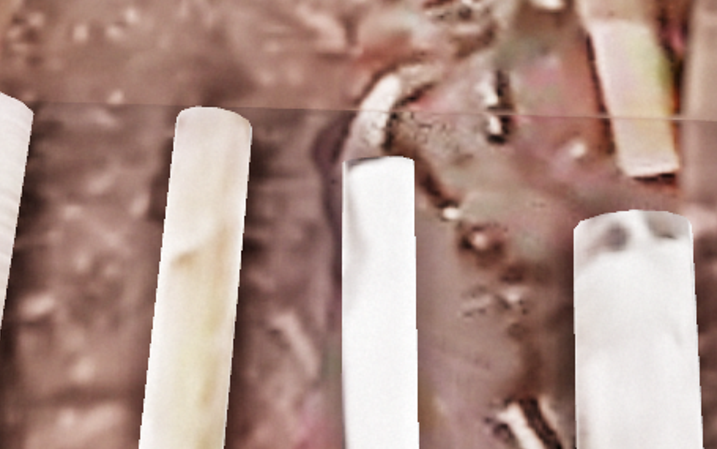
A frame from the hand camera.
The short white conduit offcut @ (629, 364) appears at a camera distance of 146 millimeters.
The distance from the camera to the point at (623, 262) is 153 millimeters.
The camera is separated from the point at (115, 207) by 191 millimeters.
The point at (215, 391) lies at roughly 161 millimeters from the camera.
The short white conduit offcut @ (629, 364) lies at a distance from the point at (623, 262) of about 22 millimeters.
From the viewpoint of this photo, the slim cream rod @ (191, 238) is 168 millimeters away.
The depth of the point at (440, 367) is 173 millimeters.
The estimated distance from the slim cream rod @ (191, 238) to the point at (155, 271) is 24 millimeters.
